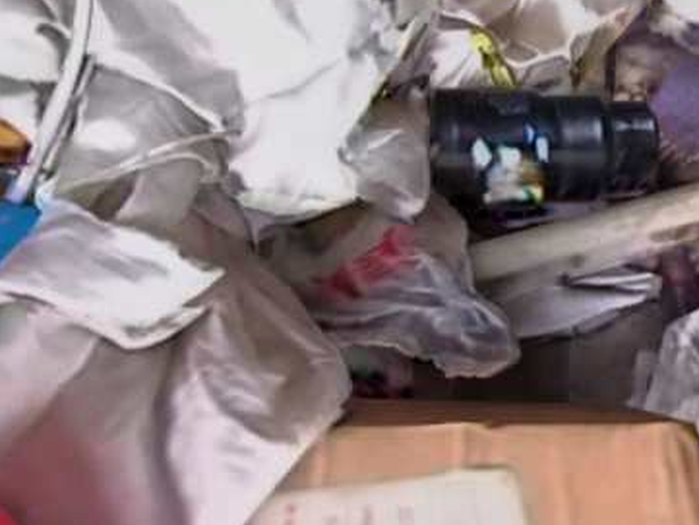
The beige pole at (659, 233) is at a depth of 37 centimetres.
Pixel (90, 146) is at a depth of 30 centimetres.
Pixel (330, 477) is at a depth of 23 centimetres.
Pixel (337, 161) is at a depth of 35 centimetres.
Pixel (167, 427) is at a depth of 24 centimetres.
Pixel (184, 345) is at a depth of 27 centimetres.
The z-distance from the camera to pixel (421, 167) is 35 centimetres.
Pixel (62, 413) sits 24 centimetres from the camera.
